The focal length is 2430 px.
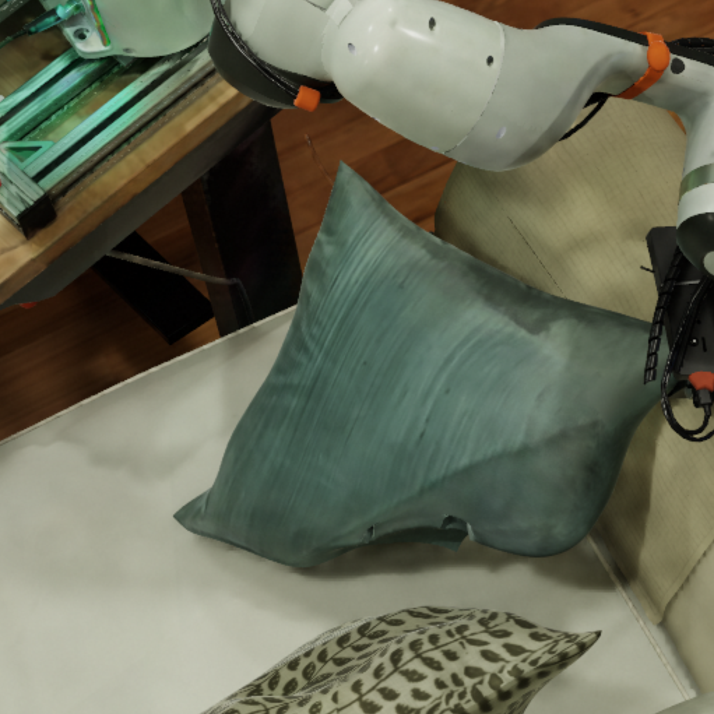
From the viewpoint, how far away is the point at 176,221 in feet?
10.386

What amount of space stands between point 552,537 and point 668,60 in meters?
0.475

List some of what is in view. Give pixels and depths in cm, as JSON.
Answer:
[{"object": "blue pillow", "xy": [383, 410], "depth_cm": 219.7}]

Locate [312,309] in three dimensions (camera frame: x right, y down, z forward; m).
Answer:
(-0.042, -0.044, 2.255)

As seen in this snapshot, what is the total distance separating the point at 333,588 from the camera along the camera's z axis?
234.8 centimetres

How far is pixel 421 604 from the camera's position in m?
2.338

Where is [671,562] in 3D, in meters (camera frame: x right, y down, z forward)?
(0.294, 0.192, 2.269)

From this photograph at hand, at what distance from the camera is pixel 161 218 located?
317.0cm

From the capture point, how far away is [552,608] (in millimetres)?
2327

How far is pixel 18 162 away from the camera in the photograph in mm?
2281

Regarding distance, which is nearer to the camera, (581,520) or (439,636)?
(439,636)

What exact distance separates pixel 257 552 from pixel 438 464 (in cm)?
22.1

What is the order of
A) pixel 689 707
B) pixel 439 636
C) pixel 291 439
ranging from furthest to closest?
pixel 291 439 > pixel 689 707 > pixel 439 636

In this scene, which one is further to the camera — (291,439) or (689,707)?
(291,439)

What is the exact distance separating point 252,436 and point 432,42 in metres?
0.576

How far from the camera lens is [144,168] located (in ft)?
7.584

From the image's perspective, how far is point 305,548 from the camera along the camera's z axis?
225.8 centimetres

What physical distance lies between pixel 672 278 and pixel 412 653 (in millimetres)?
398
